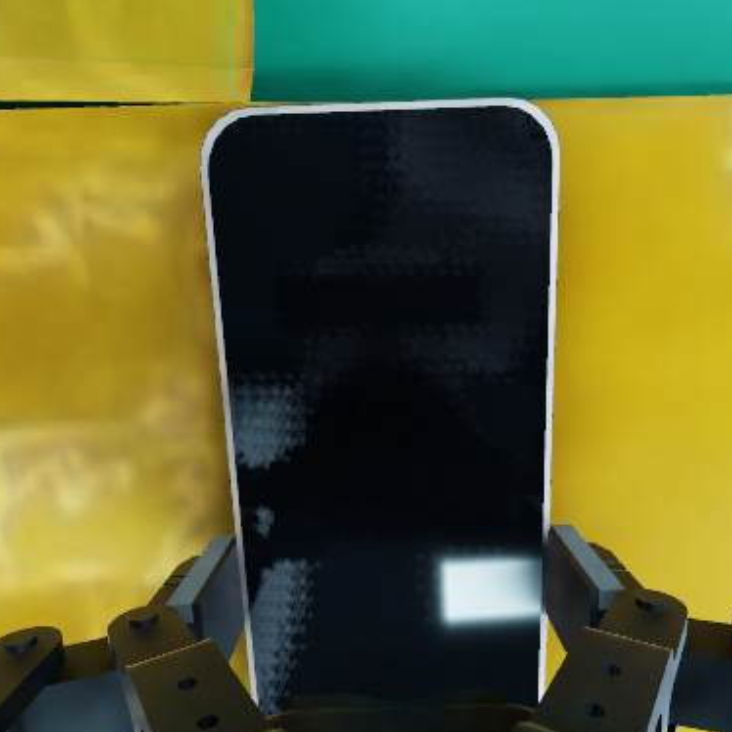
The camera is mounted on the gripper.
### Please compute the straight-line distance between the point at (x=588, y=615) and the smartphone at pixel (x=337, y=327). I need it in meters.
0.077 m

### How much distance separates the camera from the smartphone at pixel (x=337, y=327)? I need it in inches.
5.1 in

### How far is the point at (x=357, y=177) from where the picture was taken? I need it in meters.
0.125 m

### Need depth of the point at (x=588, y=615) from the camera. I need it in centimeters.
10.6 cm

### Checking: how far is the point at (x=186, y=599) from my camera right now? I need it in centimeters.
10.9 cm

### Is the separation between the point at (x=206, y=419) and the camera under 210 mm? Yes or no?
yes

